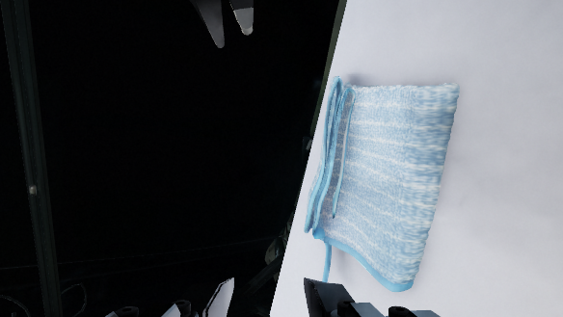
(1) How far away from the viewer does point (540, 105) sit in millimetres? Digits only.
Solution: 150
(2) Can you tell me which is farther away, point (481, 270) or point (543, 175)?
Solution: point (481, 270)
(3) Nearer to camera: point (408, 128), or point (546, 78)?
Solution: point (546, 78)
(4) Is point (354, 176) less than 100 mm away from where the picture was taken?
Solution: No.
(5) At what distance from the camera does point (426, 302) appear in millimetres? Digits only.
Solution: 207
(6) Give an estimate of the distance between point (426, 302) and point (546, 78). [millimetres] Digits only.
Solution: 159
